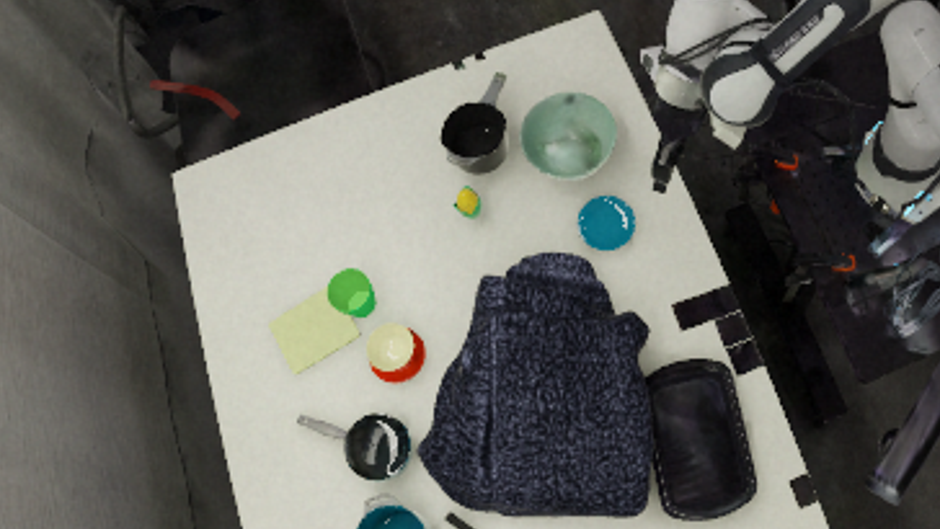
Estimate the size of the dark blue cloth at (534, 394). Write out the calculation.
Actual span ≈ 41.7 cm
Opposite edges: (534, 256), (534, 515)
Span in the image = 515 - 256 = 259 px
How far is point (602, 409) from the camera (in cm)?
128.2
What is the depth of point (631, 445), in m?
1.257
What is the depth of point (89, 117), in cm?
204.2
